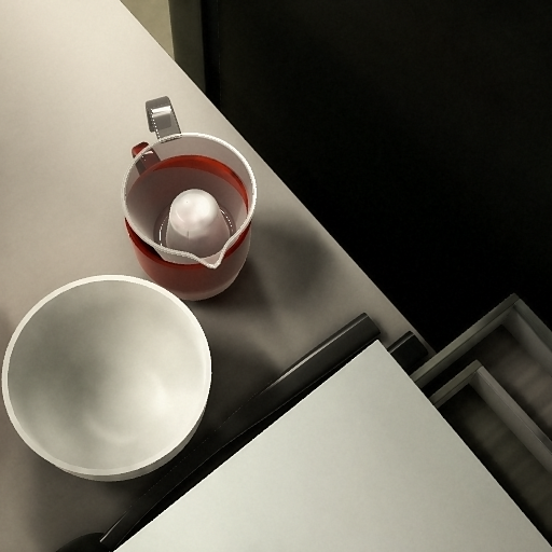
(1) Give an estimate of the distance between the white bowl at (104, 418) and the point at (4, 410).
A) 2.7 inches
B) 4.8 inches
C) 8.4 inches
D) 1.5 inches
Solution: A) 2.7 inches
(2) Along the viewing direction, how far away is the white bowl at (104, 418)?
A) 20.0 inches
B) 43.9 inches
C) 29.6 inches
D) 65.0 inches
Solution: C) 29.6 inches
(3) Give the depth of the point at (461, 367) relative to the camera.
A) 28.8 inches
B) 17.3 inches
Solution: A) 28.8 inches
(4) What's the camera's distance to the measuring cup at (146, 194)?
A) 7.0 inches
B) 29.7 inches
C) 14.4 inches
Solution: B) 29.7 inches
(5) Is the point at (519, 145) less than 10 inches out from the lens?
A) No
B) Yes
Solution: A) No
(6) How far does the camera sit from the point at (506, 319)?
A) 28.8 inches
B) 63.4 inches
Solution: A) 28.8 inches
